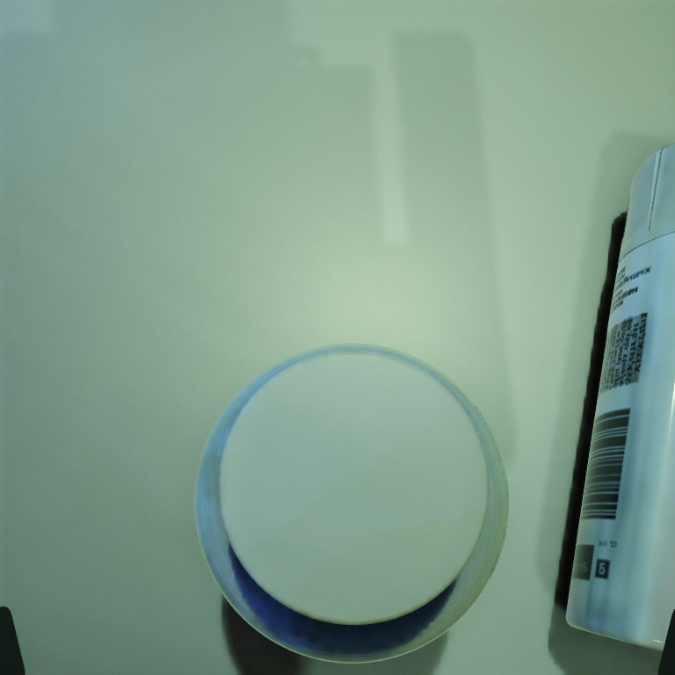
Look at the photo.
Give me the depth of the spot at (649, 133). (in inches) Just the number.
9.3
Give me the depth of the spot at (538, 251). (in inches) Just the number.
8.9
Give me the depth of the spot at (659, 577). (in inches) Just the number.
6.3
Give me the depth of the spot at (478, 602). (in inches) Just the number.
7.9
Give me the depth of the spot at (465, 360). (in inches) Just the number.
8.6
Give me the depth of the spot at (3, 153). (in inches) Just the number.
9.3
